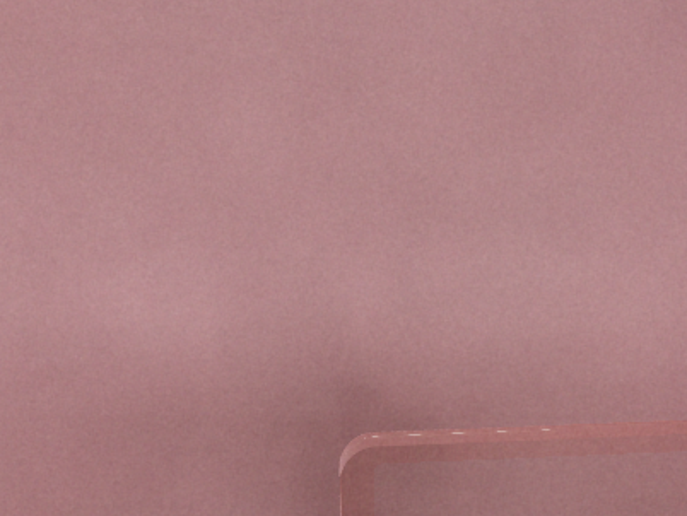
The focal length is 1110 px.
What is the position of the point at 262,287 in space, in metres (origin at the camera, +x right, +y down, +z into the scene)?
(-0.012, 0.004, 0.164)

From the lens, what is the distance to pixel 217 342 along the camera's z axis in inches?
6.49

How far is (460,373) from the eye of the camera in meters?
0.166

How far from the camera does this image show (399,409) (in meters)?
0.166

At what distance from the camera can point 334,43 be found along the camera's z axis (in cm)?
16.1

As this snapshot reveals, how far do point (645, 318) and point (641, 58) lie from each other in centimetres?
3.8

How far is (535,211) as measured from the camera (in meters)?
0.164

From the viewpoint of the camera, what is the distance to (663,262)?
0.542 feet

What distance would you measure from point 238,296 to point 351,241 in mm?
19

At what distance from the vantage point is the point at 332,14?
0.160 m

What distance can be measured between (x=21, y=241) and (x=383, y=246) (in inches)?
2.09

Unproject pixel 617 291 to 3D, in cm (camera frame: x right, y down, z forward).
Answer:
(4.1, 0.5, 16.5)

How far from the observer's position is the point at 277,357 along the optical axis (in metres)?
0.165

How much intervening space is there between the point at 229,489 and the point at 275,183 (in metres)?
0.046

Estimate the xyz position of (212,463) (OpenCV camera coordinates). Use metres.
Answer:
(-0.020, 0.031, 0.167)

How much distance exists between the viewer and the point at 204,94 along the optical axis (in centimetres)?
16.1

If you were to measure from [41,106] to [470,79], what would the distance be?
0.062 metres

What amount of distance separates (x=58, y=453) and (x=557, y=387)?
7.5 cm
